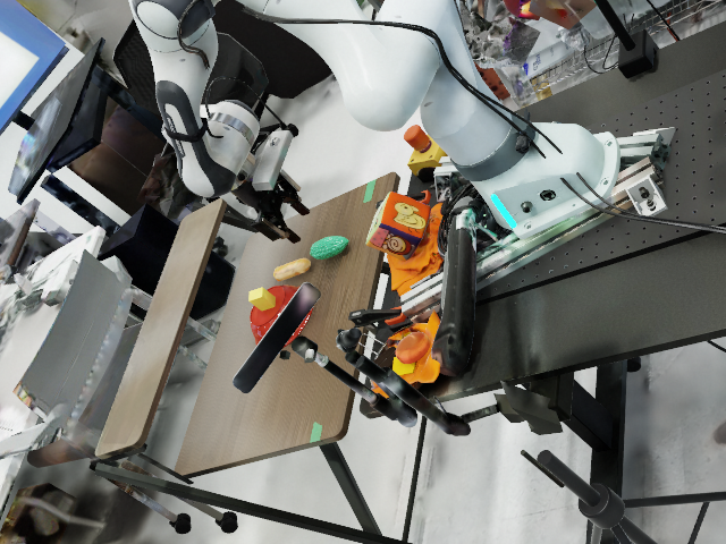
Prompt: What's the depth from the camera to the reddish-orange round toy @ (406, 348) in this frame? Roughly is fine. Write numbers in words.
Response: Five feet.

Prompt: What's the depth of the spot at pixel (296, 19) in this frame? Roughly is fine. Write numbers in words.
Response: Four feet.

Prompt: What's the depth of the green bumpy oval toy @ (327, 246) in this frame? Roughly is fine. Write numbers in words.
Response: Seven feet.

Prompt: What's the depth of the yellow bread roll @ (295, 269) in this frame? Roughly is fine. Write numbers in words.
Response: Seven feet.

